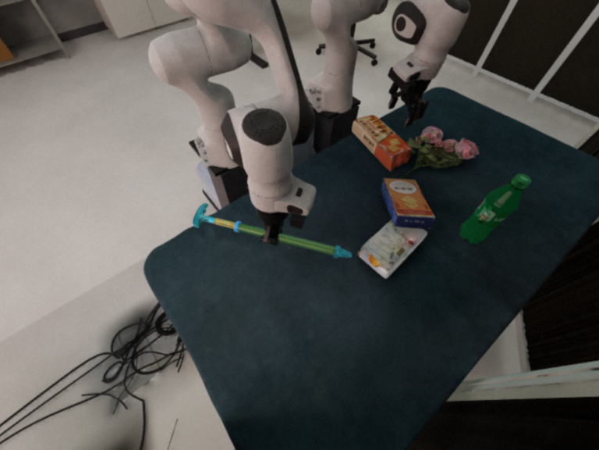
<question>Please determine whether the green plastic bottle at x=480, y=218 is closer to the camera than the pink artificial flower bouquet at x=432, y=151.</question>
<answer>Yes.</answer>
<question>Could you estimate how far the snack package at x=376, y=138 is from the camera?</question>
<answer>Roughly 94.4 centimetres.</answer>
<question>Not the pixel distance, the real one: how far is the snack package at x=376, y=138 from point x=332, y=143?</question>
<answer>Roughly 28.5 centimetres.</answer>
<question>I'd like to know the distance between point x=140, y=212 and the green plastic bottle at x=480, y=218.</question>
<answer>Roughly 179.4 centimetres.</answer>
<question>Q: distance between point x=331, y=77 and the pink artificial flower bouquet at x=432, y=151?</question>
<answer>Roughly 44.6 centimetres.</answer>
<question>Which of these two is further from the camera: point x=267, y=187, point x=140, y=212?</question>
<answer>Point x=140, y=212.</answer>
<question>What distance is point x=332, y=143 from the camera at?</question>
<answer>Roughly 119.7 centimetres.</answer>
